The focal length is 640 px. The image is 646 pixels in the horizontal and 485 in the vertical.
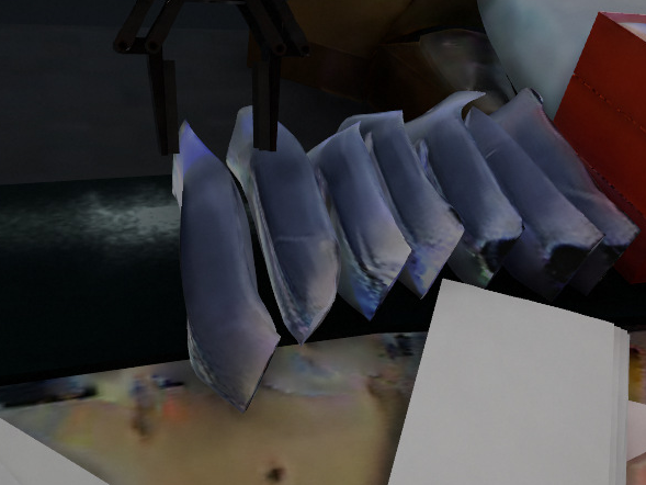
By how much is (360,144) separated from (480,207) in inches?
4.43

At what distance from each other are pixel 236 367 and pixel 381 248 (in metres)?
0.14

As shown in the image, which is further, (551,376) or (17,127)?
(17,127)

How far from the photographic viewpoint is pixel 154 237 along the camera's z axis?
0.54 m

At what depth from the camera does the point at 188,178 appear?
0.48 meters

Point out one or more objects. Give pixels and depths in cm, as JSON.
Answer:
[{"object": "packed bag", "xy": [218, 228], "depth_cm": 42.6}]

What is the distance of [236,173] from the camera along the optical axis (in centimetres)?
60.5

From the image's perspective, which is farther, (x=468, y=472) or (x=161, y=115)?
(x=161, y=115)

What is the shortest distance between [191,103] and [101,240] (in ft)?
6.17

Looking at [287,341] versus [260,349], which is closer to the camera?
[260,349]

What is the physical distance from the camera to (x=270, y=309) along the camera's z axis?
0.49 m

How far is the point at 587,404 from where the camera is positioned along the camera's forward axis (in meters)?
0.45

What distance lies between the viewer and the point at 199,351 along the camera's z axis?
1.319ft

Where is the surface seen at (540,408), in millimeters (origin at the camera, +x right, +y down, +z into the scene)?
(149, 114, 439)

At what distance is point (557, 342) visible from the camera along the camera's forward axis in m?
0.49

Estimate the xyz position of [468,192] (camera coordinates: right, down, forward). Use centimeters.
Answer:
(11.9, -4.1, 52.4)

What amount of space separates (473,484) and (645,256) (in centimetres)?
29.8

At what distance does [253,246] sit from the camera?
21.69 inches
